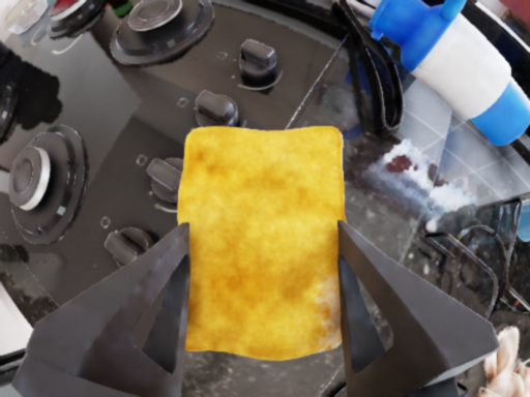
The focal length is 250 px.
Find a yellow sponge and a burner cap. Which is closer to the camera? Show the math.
Yellow sponge: pixel (282, 241), depth ≈ 9.9 cm
Burner cap: pixel (24, 190), depth ≈ 18.1 cm
Depths: 9.9 < 18.1
Answer: yellow sponge
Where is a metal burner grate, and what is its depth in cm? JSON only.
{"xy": [513, 293], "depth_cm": 17.3}
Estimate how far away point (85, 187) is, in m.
0.217
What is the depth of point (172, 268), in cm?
8.0
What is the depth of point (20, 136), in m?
0.232
